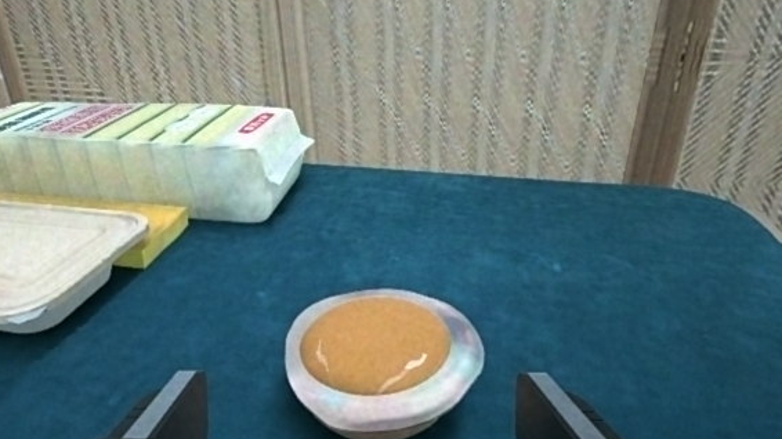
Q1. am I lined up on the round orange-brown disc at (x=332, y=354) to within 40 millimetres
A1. yes

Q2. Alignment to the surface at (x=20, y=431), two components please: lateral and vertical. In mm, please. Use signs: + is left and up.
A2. [157, -59]

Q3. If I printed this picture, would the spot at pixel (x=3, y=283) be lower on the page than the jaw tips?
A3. no

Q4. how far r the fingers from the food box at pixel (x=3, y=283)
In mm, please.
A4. 254

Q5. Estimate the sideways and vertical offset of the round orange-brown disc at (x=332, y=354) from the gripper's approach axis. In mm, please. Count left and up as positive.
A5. [11, -15]

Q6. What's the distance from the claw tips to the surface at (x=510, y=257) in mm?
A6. 239

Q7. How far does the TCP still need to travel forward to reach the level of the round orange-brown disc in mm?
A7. 69

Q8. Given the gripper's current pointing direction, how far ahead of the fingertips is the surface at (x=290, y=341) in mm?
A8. 90

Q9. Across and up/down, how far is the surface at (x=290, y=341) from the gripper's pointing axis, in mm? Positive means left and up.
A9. [31, -17]

